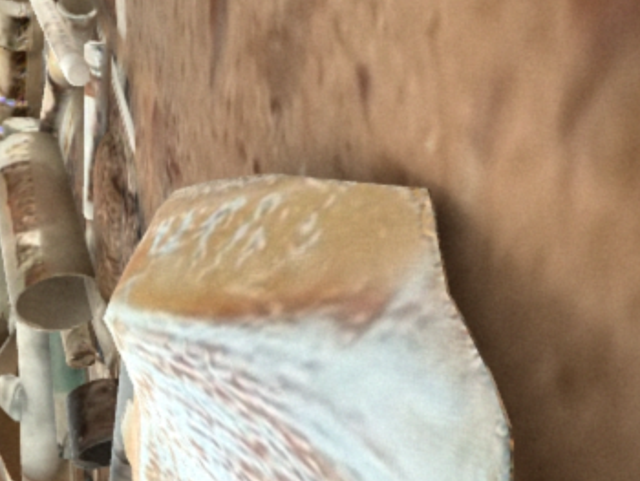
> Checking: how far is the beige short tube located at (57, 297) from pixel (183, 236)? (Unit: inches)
13.4 in
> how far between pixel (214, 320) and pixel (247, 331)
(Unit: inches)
0.4 in
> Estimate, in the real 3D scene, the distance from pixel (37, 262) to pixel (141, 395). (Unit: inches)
10.3 in
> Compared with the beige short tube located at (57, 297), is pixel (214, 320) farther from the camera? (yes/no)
No
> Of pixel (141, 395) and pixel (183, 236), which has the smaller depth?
Pixel (183, 236)
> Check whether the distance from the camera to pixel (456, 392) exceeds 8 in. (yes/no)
No
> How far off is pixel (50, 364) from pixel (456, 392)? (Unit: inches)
20.7 in
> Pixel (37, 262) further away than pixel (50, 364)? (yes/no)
No
